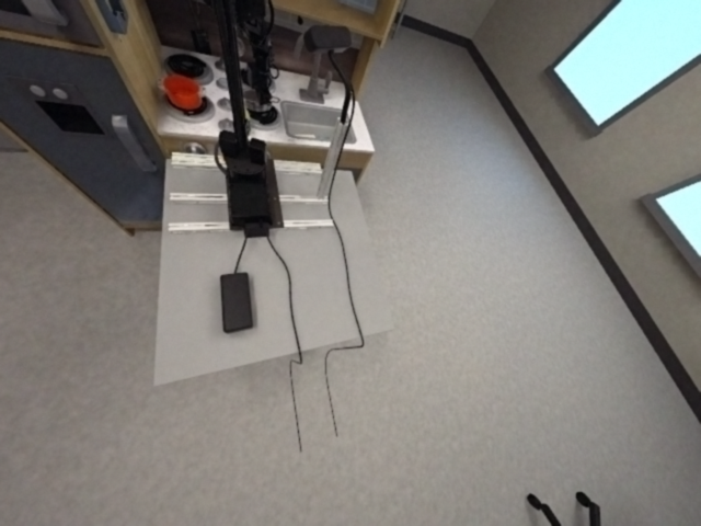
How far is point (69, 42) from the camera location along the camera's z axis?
17.14 inches

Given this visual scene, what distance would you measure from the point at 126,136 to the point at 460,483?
1.876 m

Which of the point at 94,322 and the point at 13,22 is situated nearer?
the point at 13,22

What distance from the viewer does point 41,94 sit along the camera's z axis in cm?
48.9

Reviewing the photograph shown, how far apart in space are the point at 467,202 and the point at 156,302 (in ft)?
7.274

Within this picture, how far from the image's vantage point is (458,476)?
1087 millimetres

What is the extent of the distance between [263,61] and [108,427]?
129.3cm

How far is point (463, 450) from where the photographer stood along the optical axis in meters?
1.139

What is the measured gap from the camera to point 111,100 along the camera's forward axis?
0.534 meters

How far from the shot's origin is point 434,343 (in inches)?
51.76

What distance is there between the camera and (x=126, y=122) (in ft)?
1.857

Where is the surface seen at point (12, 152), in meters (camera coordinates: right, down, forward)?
(-1.536, -0.501, 1.001)

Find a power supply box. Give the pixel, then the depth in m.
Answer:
[232,304], 0.480 m

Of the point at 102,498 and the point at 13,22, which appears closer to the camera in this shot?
the point at 13,22

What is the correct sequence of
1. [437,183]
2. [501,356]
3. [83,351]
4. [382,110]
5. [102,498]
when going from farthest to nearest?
[382,110] → [437,183] → [501,356] → [83,351] → [102,498]

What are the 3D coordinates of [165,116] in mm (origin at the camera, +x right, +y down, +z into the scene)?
(-532, -422, 635)

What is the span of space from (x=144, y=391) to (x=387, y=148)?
2086 millimetres

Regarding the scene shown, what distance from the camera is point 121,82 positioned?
0.508 metres

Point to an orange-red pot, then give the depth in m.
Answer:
(188, 100), 0.620 m

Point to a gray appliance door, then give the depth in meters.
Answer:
(77, 112), 0.580 meters
